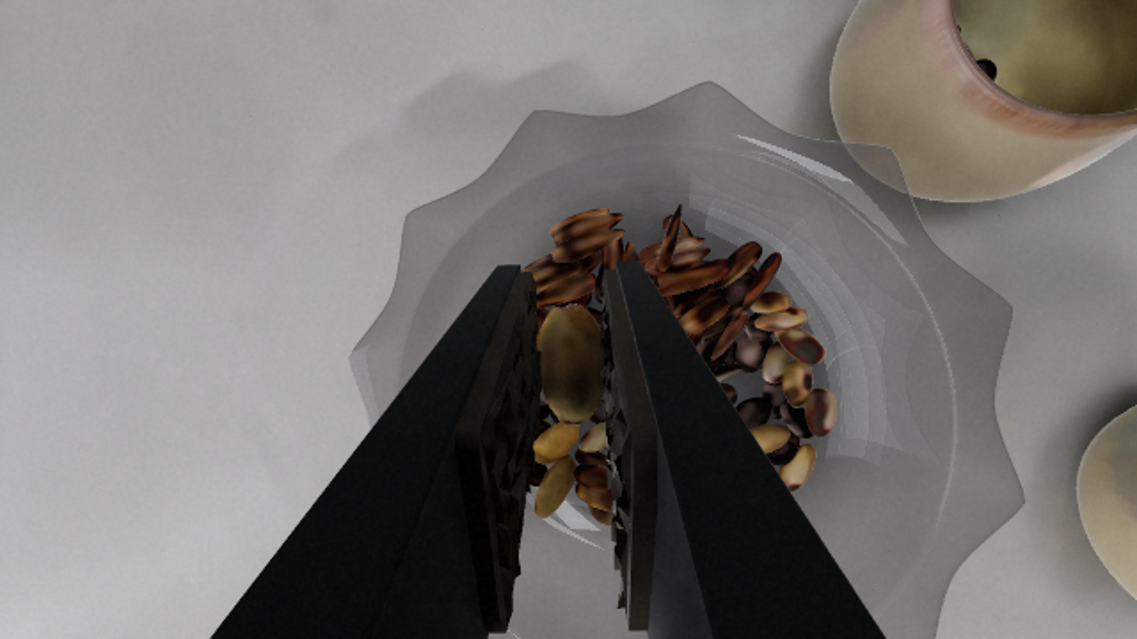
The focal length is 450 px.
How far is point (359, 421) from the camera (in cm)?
20.1
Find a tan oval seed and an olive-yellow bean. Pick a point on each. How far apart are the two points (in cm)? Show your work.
Tan oval seed: pixel (802, 315), depth ~ 15.0 cm
Olive-yellow bean: pixel (555, 478), depth ~ 16.8 cm
Gap across the image ~ 10.2 cm
Depth gap = 16.8 - 15.0 = 1.8 cm
Distance = sqrt(gap across the image**2 + depth gap**2) = sqrt(10.2**2 + 1.8**2) = 10.4 cm
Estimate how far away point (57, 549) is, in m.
0.234
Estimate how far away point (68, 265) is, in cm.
22.5
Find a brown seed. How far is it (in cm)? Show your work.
Position in the image: (775, 258)
Edges: (744, 310), (779, 252)
Apparent size = sqrt((779 - 744)**2 + (310 - 252)**2) = 68 px
Physical size ~ 2.2 cm
Depth = focal length * physical size / apparent size = 450 * 2.2 / 68 = 14.6 cm
